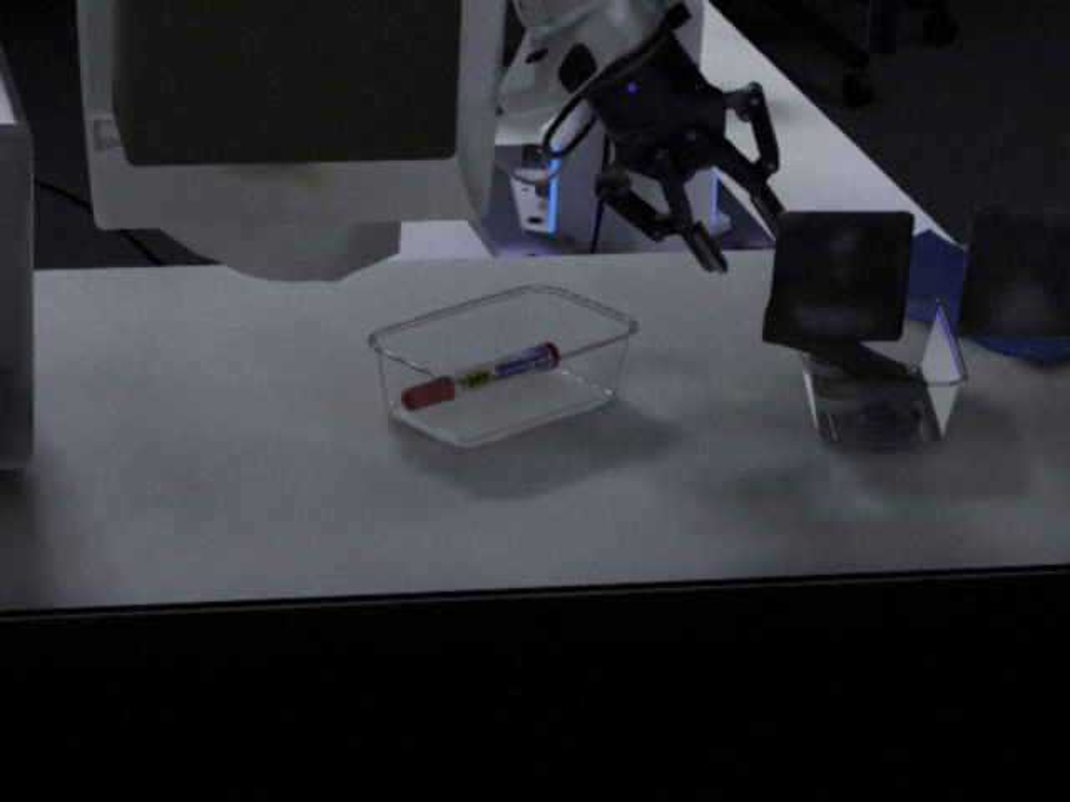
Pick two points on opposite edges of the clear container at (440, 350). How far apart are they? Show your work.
Real size ~ 18.9 cm
Edge pixels: (382, 400), (636, 325)
Apparent size = sqrt((636 - 382)**2 + (400 - 325)**2) = 265 px
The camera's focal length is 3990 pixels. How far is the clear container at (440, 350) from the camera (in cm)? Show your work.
Depth = focal length * real size / apparent size = 3990 * 18.9 / 265 = 284.6 cm
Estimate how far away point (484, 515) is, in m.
2.597
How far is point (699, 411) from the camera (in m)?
2.771
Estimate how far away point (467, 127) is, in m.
2.436
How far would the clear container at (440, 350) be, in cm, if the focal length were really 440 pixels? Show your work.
Depth = focal length * real size / apparent size = 440 * 18.9 / 265 = 31.4 cm
